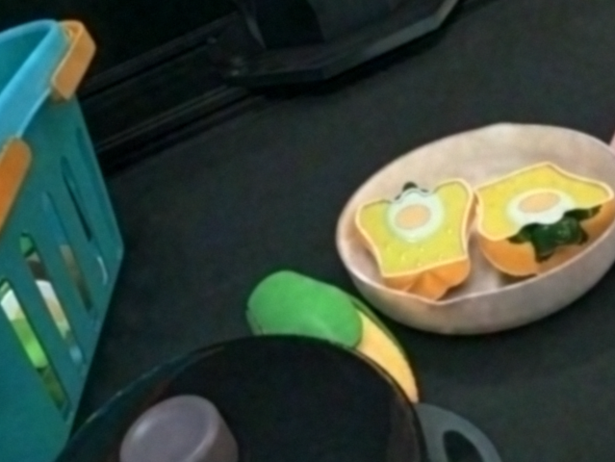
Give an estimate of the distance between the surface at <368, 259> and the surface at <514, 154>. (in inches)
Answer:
3.4
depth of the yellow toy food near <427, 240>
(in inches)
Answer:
11.6
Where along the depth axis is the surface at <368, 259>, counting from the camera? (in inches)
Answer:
12.8
